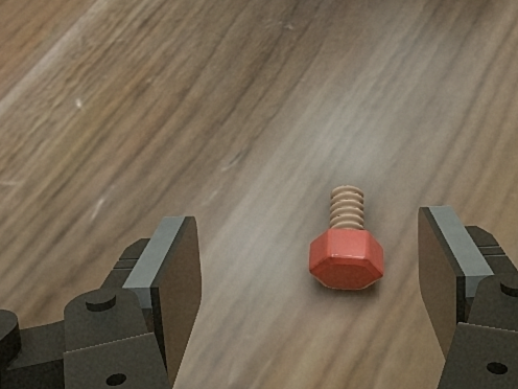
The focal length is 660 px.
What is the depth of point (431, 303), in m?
0.140
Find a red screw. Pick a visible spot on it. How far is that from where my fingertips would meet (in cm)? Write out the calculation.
Where the fingertips would meet: at (308, 256), depth ~ 15.1 cm
Red screw: at (349, 249), depth ~ 21.6 cm
Forward = object depth - fingertip depth = 21.6 - 15.1 = 6.5 cm
Right of the fingertips ~ 1.6 cm
Down from the fingertips ~ 1.2 cm
Distance = sqrt(forward**2 + right**2 + down**2) = sqrt(6.5**2 + 1.6**2 + 1.2**2) = 6.8 cm
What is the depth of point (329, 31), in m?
0.283
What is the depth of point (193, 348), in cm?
22.5
